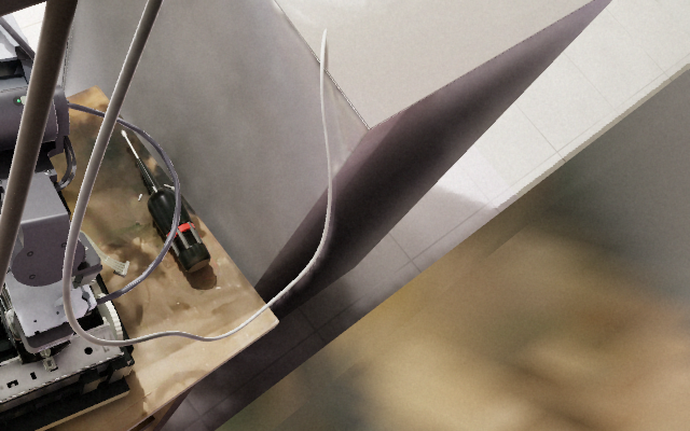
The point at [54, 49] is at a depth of 20.6 centimetres.
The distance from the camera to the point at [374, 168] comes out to 94.6 centimetres.
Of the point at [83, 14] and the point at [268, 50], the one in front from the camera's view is the point at [268, 50].
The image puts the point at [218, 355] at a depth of 99.3 centimetres.
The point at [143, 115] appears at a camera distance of 111.4 centimetres.
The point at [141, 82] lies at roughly 107.4 centimetres from the camera.
